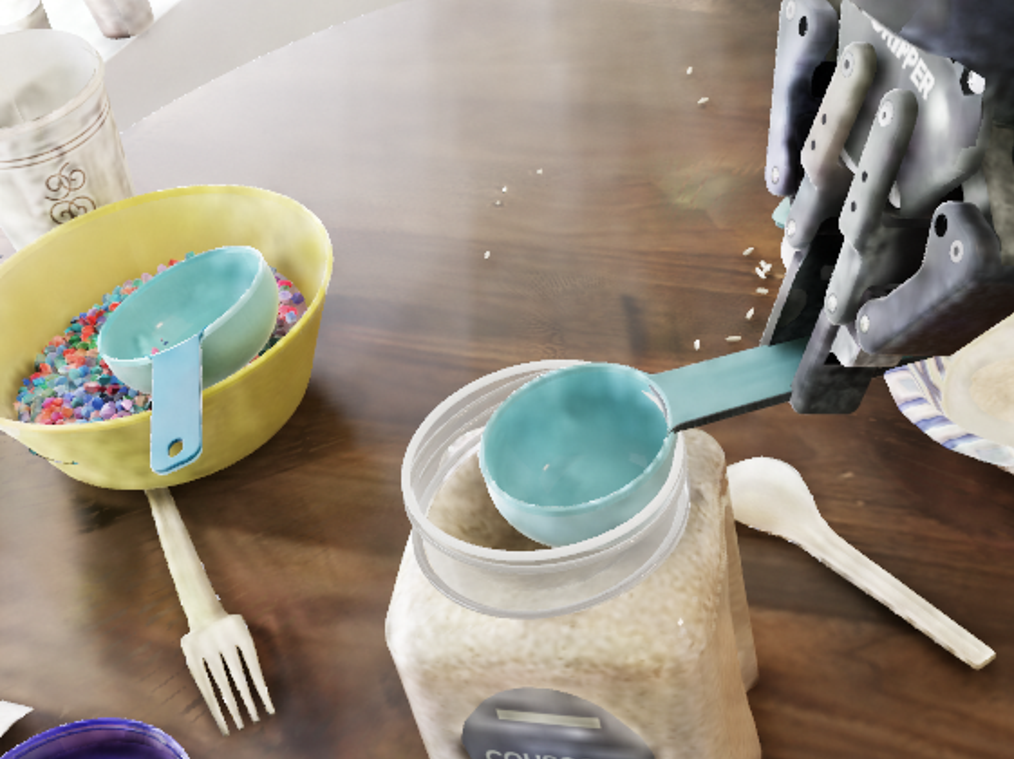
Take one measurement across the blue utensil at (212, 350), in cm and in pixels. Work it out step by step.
Physical size ≈ 6.8 cm
Edges: (130, 387), (276, 322)
Size in the image = √((276 - 130)² + (387 - 322)²) = 160 px
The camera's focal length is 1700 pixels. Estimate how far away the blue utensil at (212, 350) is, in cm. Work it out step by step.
Depth = focal length · physical size / size in the image = 1700 · 6.8 / 160 = 72.2 cm
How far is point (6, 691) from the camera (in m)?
0.68
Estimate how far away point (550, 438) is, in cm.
53.6
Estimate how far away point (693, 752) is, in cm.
51.7
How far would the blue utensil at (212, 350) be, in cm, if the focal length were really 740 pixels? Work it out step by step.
Depth = focal length · physical size / size in the image = 740 · 6.8 / 160 = 31.4 cm
